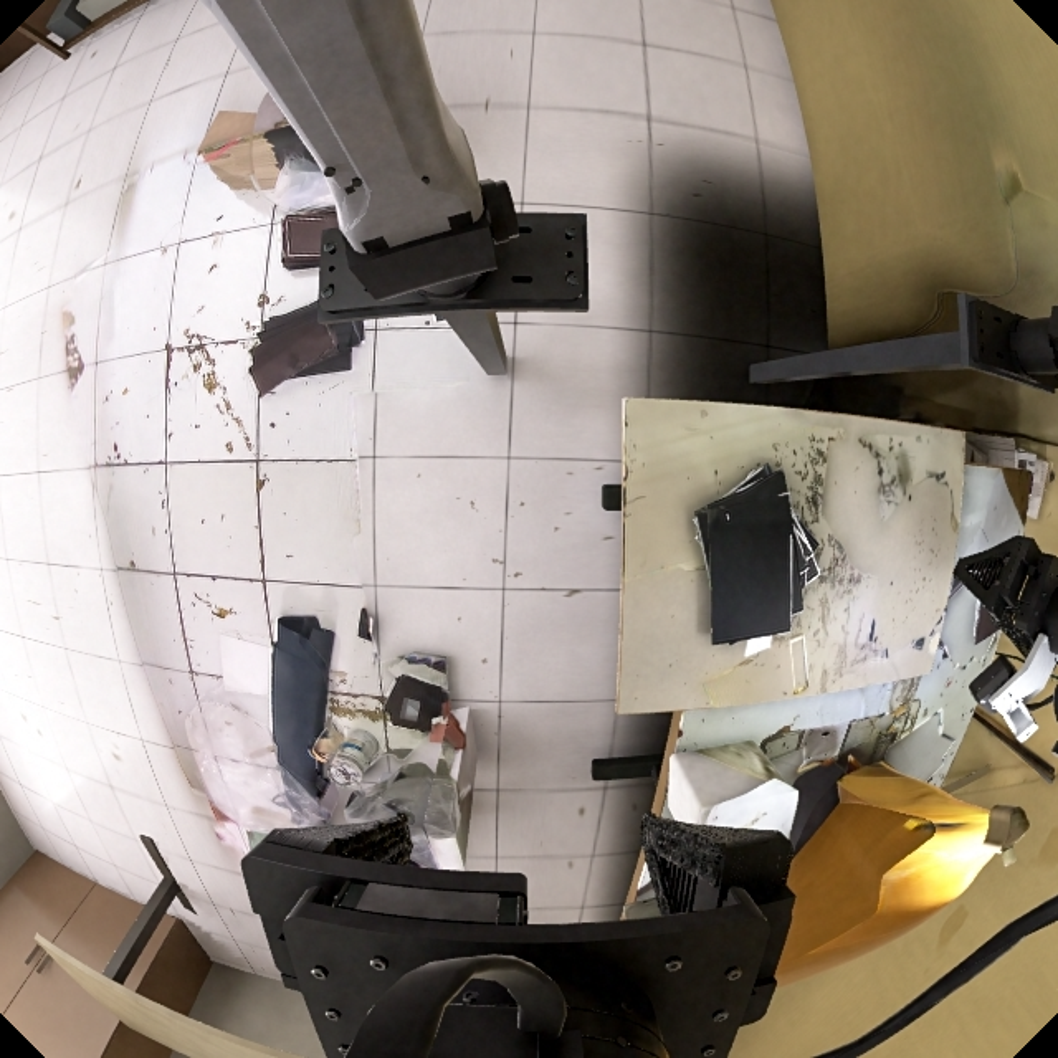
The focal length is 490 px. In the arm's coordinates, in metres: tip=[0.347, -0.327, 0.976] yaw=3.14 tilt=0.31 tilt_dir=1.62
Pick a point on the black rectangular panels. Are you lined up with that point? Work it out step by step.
Black rectangular panels: at (743, 546)
Where the gripper would land: (522, 488)
Offset right in the picture: about 0.175 m
Offset up in the picture: about 0.059 m, after correcting for the viewing angle (in raw pixels, the point is below the landing spot)
Picture right, in the arm's axes = (cos(yaw), sin(yaw)) = (cos(3.14), sin(3.14)) = (-1.000, 0.002)
Picture up, in the arm's axes = (-sin(yaw), cos(yaw)) = (-0.002, -1.000)
Move = offset right * picture right + offset up * picture up = 0.175 * (-1.000, 0.002) + 0.059 * (-0.002, -1.000) = (-0.175, -0.059) m
Goal = tip + move = (0.347, -0.327) + (-0.175, -0.059) = (0.172, -0.386) m
Distance to move = sqrt((-0.175)^2 + (-0.059)^2) = 0.185 m
Lined up (within 0.02 m)? 0.185 >= 0.02, so no
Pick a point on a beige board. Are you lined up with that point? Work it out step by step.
Beige board: at (850, 633)
Where the gripper would land: (522, 488)
Offset right in the picture: about 0.315 m
Offset up in the picture: about -0.033 m
Picture right, in the arm's axes = (cos(yaw), sin(yaw)) = (cos(3.14), sin(3.14)) = (-1.000, 0.002)
Picture up, in the arm's axes = (-sin(yaw), cos(yaw)) = (-0.002, -1.000)
Move = offset right * picture right + offset up * picture up = 0.315 * (-1.000, 0.002) + (-0.033) * (-0.002, -1.000) = (-0.315, 0.034) m
Goal = tip + move = (0.347, -0.327) + (-0.315, 0.034) = (0.032, -0.293) m
Distance to move = sqrt((-0.315)^2 + 0.034^2) = 0.317 m
Lined up (within 0.02 m)? 0.317 >= 0.02, so no
